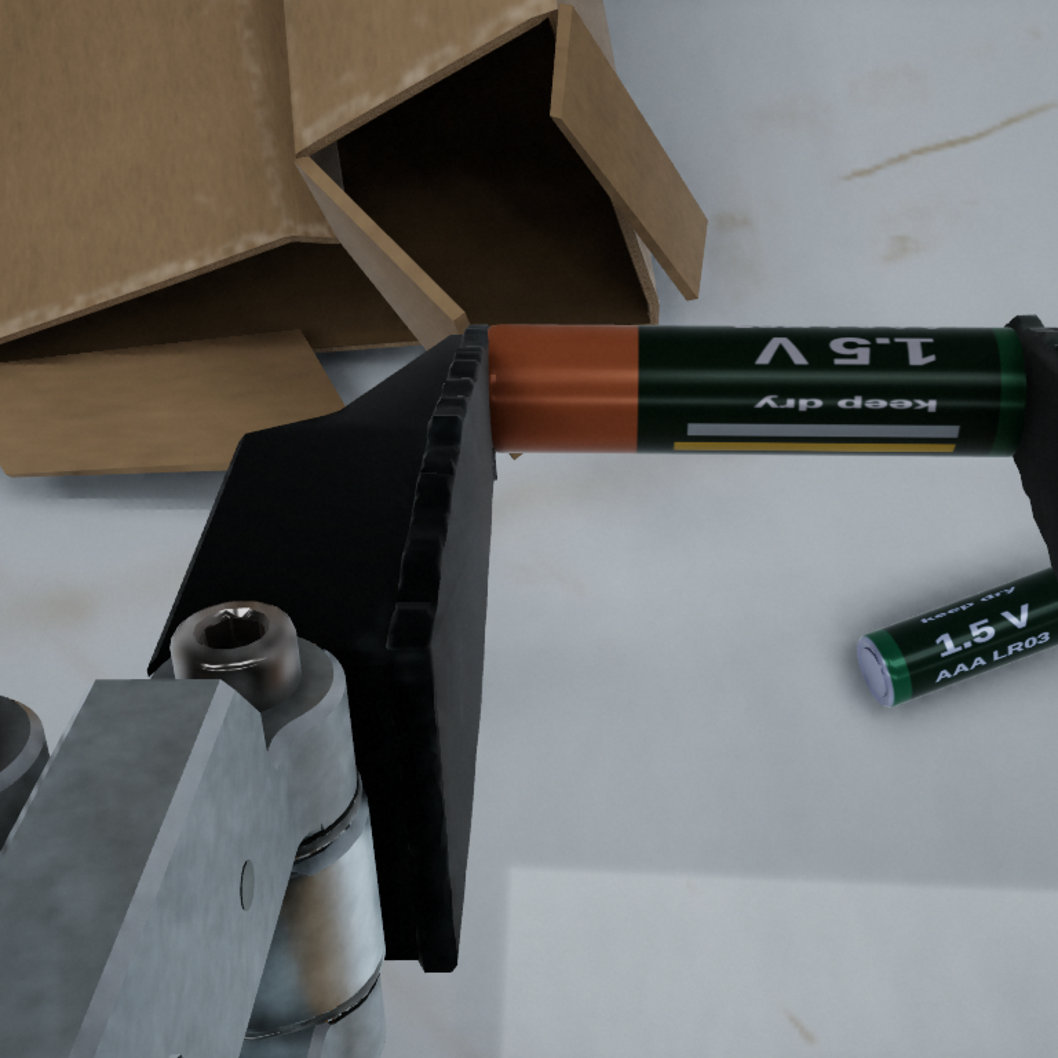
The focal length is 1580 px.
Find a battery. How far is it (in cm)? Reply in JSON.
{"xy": [754, 376], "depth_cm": 12.2}
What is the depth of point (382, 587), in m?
0.082
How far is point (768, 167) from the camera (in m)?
0.242
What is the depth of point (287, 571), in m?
0.083
